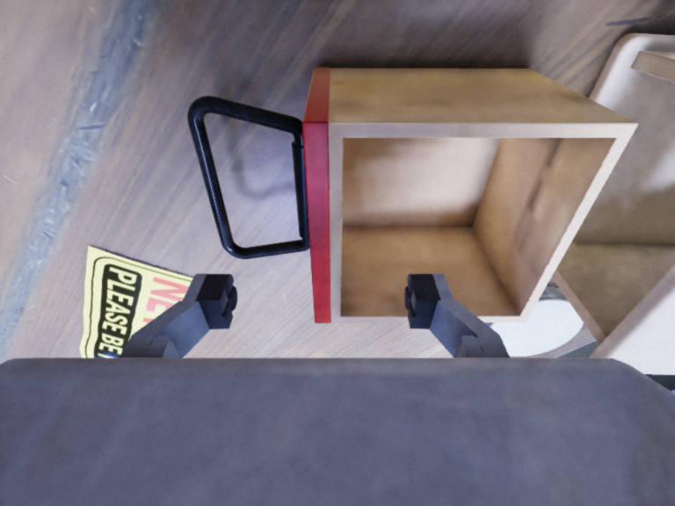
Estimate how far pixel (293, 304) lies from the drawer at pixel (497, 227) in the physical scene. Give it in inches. 7.3 in
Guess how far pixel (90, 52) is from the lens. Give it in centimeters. 18.4 cm
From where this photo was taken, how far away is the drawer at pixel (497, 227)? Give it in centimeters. 21.7 cm
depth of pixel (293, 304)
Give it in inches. 12.5 in
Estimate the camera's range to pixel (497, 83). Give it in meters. 0.165 m
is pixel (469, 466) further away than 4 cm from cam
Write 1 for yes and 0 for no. 1
